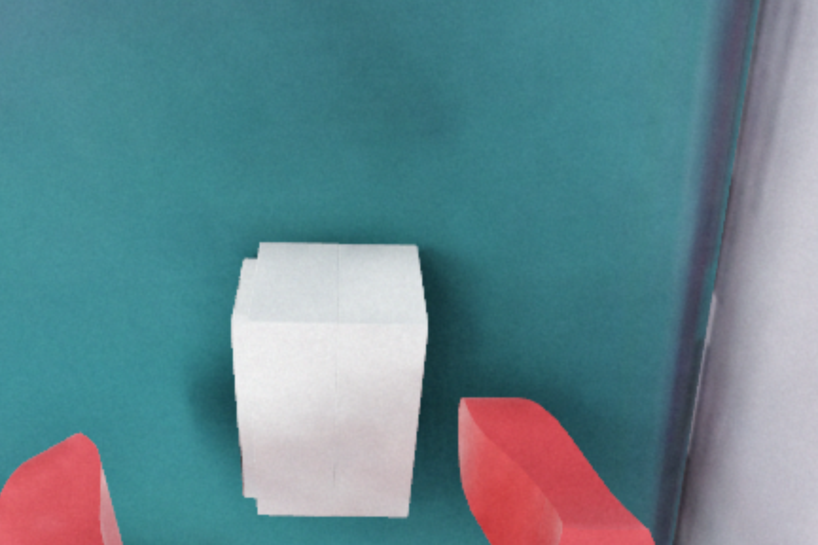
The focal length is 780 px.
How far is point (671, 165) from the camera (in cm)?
9.0
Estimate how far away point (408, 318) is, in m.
0.083
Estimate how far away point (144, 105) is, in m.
0.085
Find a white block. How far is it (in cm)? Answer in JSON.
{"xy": [341, 413], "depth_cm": 9.0}
